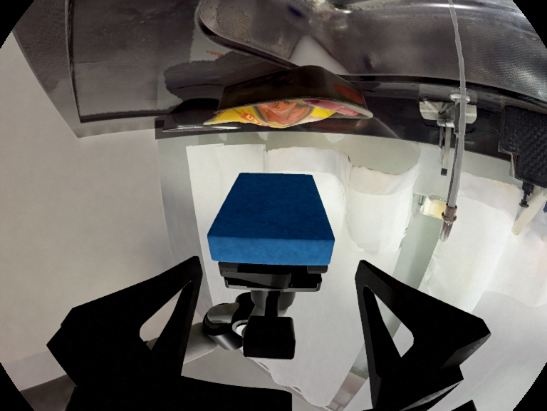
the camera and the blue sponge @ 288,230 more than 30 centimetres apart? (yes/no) No.
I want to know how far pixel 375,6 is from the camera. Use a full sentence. In this image, the depth of pixel 375,6 is roughly 26.0 centimetres.
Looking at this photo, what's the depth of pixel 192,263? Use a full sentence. Along the camera's viewing axis, pixel 192,263 is 10.4 centimetres out.
